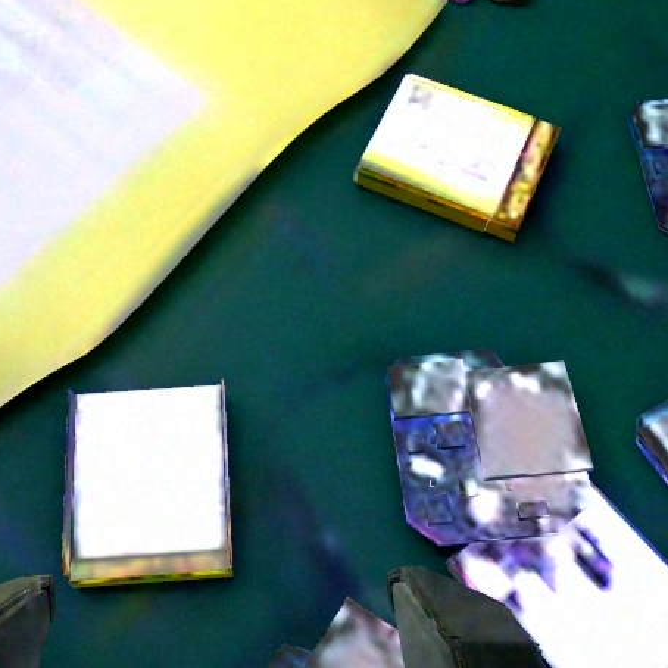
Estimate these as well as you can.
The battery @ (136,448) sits 15cm from the camera.
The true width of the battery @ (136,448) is 3cm.
